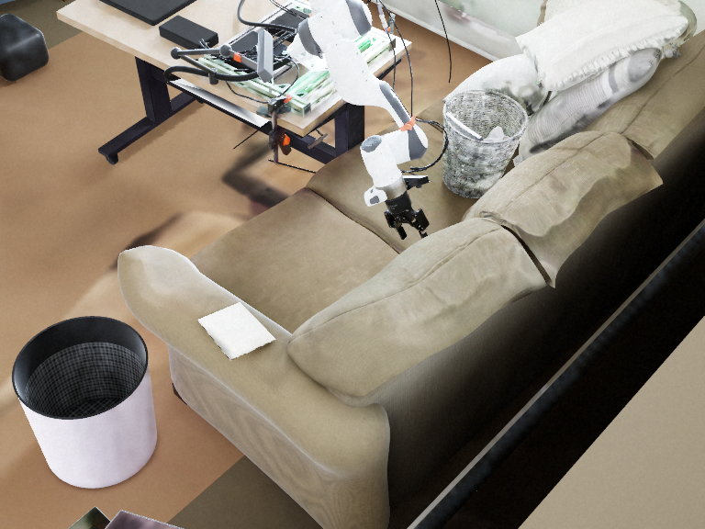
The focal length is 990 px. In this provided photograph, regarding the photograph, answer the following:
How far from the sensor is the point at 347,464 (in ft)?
7.92

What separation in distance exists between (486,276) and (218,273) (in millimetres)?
909

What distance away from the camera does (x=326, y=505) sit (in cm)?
272.3

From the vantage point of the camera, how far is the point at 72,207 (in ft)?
13.11

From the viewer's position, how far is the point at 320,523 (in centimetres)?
282.3

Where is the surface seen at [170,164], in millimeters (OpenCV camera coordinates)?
(-767, -419, 4169)

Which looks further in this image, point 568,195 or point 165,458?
point 165,458

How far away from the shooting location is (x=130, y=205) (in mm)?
3996

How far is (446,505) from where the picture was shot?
288.8 cm

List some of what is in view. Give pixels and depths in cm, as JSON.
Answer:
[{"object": "large cream pillow", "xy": [553, 50], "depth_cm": 317.3}, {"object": "white bin", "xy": [86, 385], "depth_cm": 325.8}, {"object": "grey wicker basket", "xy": [451, 178], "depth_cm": 328.2}, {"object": "white paper", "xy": [239, 329], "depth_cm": 255.9}, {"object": "couch", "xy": [486, 275], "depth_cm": 253.2}]

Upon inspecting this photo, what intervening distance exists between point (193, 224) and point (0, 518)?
1.37 meters

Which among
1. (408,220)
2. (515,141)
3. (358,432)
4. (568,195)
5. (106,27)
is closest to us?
(358,432)

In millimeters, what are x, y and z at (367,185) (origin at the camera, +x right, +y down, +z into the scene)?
(51, -266, 3324)

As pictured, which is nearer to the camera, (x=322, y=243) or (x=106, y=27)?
(x=322, y=243)

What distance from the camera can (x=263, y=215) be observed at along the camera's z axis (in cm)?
322.8

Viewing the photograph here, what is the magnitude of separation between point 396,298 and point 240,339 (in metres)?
0.42

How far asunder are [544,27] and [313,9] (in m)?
0.80

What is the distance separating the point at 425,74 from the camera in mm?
4590
